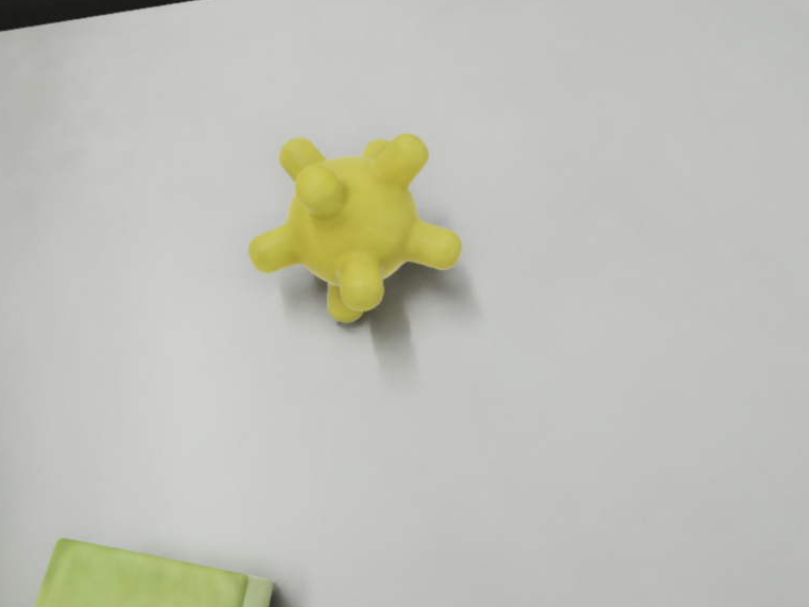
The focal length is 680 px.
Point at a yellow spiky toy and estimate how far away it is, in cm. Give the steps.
Location: (347, 197)
Edge pixels: (249, 256), (413, 196)
Span in pixels = √((413 - 249)² + (256 - 196)²) = 175 px
True span ≈ 6.2 cm
Distance from the camera = focal length × true span / span in pixels = 680 × 6.2 / 175 = 24.1 cm
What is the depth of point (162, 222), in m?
0.290
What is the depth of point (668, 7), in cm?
33.3
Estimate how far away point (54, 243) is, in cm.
28.8
